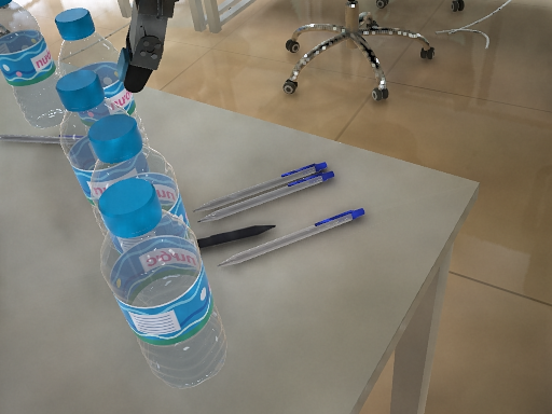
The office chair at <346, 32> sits 204 centimetres from the camera.
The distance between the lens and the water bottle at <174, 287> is 30 centimetres.
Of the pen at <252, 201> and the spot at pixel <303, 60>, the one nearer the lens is the pen at <252, 201>.
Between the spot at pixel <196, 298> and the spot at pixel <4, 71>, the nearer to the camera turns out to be the spot at pixel <196, 298>.
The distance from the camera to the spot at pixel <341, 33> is 204 centimetres.
